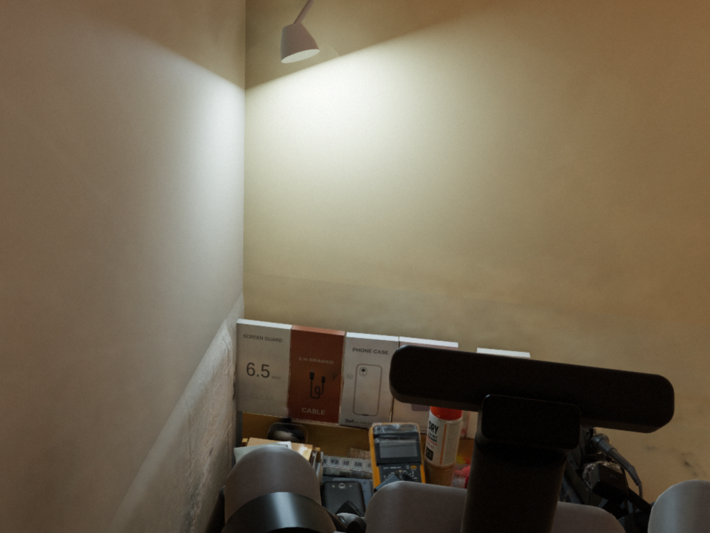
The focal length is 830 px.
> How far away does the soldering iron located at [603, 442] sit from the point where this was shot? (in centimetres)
roughly 134 cm
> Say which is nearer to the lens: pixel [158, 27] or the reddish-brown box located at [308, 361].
pixel [158, 27]
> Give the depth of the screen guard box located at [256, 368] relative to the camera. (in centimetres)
roughly 148 cm
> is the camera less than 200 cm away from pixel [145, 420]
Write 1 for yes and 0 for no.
1
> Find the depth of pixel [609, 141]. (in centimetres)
roughly 130 cm
